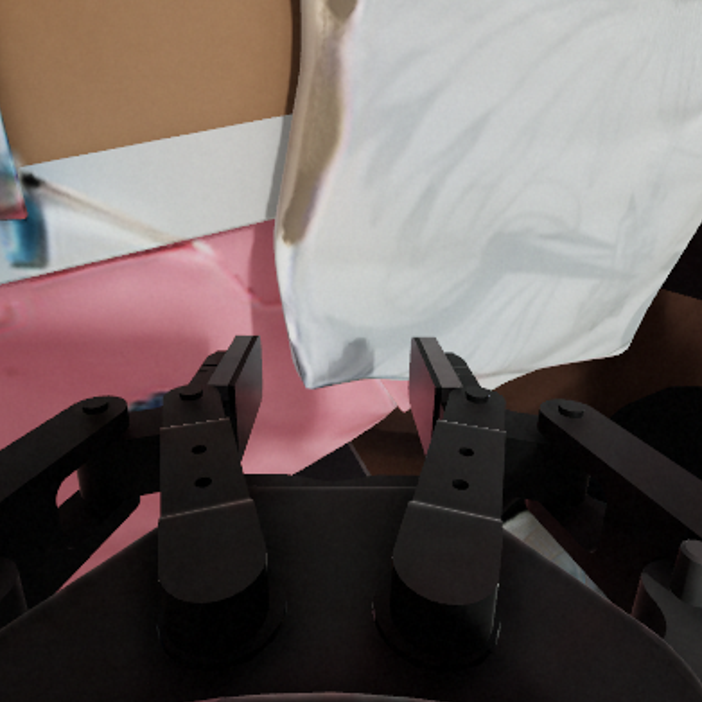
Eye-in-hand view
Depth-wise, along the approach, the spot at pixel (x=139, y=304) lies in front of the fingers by 6.7cm.
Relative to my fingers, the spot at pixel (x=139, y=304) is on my left.
